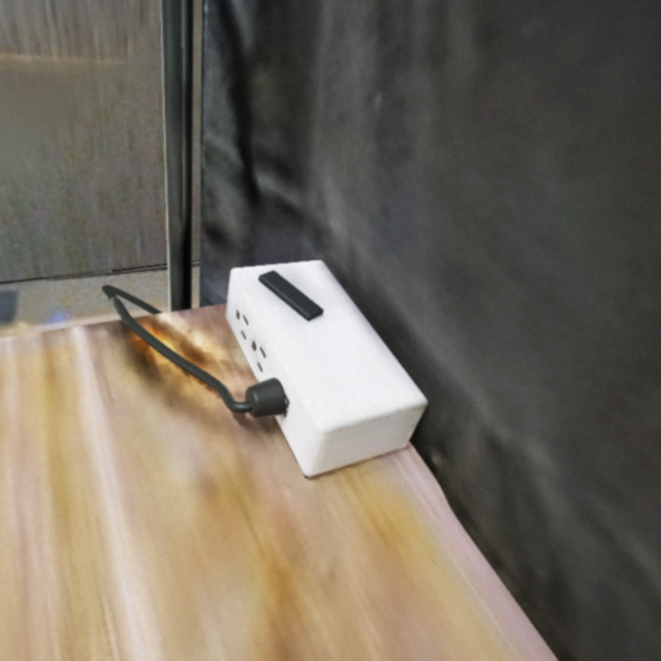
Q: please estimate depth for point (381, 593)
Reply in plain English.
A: Looks like 25.0 cm.
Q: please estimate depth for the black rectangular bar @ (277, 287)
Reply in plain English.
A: Looks like 32.8 cm.
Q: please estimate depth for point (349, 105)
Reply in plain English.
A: Looks like 28.3 cm.
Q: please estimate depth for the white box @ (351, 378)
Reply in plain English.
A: Looks like 28.9 cm.
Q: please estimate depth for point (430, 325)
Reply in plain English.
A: Looks like 27.3 cm.
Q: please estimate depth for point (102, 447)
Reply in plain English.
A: Looks like 27.9 cm.
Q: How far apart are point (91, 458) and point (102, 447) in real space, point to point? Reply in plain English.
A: Best guess: 0.8 cm.
